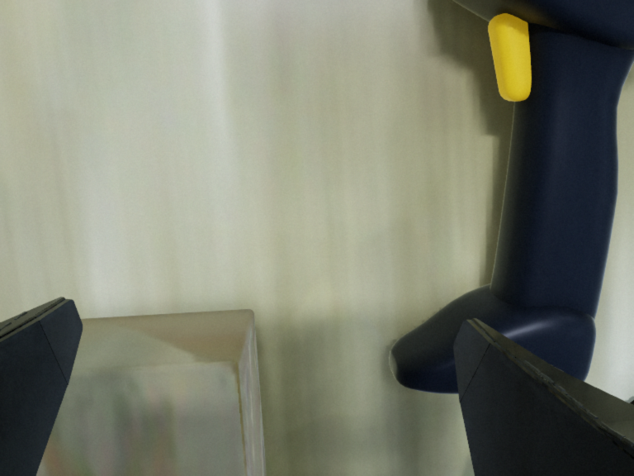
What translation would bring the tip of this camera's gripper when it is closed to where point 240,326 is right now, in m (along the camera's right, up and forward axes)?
(-0.016, -0.017, 0.087)

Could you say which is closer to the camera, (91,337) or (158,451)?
(158,451)

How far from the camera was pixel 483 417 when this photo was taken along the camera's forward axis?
0.132 m

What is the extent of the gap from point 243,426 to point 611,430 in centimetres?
13.6

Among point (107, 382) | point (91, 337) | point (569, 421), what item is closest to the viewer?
point (569, 421)

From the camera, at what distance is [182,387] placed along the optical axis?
7.81 inches

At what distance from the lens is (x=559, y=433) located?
9.9 cm

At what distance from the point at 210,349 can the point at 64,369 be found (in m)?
0.072

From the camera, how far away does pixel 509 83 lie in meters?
0.210

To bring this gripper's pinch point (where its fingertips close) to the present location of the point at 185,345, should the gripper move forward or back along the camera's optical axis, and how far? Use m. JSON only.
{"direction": "forward", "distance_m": 0.070}

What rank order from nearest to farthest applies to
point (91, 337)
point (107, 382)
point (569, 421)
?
point (569, 421), point (107, 382), point (91, 337)

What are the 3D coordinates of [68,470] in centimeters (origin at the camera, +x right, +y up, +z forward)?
(-7.6, -7.1, 20.2)

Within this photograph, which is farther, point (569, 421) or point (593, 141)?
point (593, 141)

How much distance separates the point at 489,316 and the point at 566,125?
6.6 cm

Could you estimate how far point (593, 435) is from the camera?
89 millimetres

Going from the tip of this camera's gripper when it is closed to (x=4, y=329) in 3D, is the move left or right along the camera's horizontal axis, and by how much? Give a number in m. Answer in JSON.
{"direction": "left", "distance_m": 0.045}

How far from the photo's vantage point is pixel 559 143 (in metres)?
0.206

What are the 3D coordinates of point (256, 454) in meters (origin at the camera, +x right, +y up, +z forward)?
(-0.021, -0.077, 0.234)

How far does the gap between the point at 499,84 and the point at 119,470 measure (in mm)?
172

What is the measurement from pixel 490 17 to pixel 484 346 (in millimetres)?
132

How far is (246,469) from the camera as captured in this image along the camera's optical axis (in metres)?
0.205

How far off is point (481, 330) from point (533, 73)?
0.342 ft

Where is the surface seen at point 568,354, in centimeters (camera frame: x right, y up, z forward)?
(8.2, -3.8, 21.5)

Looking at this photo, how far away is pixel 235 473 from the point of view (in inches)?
8.00

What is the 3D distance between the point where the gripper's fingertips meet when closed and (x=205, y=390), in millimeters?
67

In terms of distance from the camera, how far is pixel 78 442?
20.1 cm

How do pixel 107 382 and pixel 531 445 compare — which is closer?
pixel 531 445
